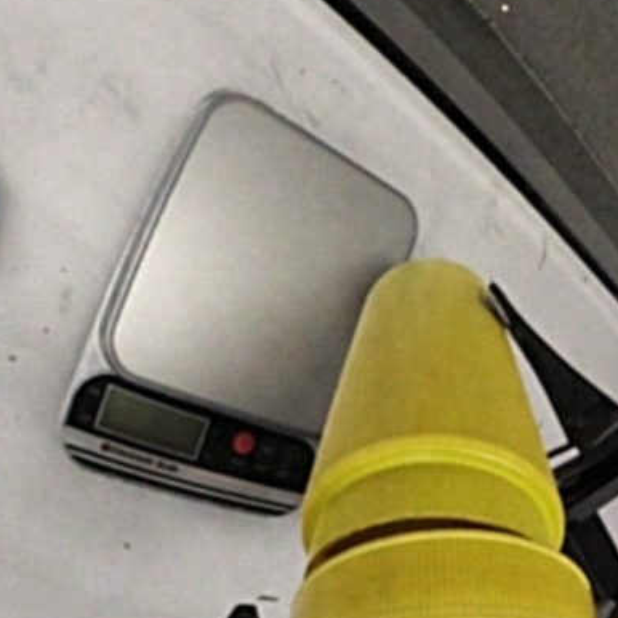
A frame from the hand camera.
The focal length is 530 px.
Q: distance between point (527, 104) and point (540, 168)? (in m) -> 0.094
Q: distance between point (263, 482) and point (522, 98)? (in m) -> 0.263
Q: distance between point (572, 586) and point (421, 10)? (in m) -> 0.272
